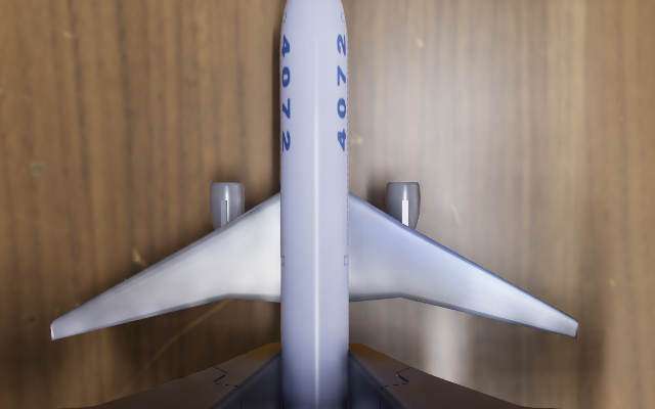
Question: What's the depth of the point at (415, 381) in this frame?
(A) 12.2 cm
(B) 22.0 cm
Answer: A

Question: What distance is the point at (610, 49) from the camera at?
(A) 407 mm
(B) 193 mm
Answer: B

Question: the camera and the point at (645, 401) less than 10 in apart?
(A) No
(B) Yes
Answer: B

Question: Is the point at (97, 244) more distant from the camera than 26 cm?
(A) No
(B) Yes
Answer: A

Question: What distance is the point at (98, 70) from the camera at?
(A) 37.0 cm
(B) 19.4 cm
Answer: B

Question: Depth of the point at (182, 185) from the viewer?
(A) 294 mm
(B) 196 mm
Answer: B

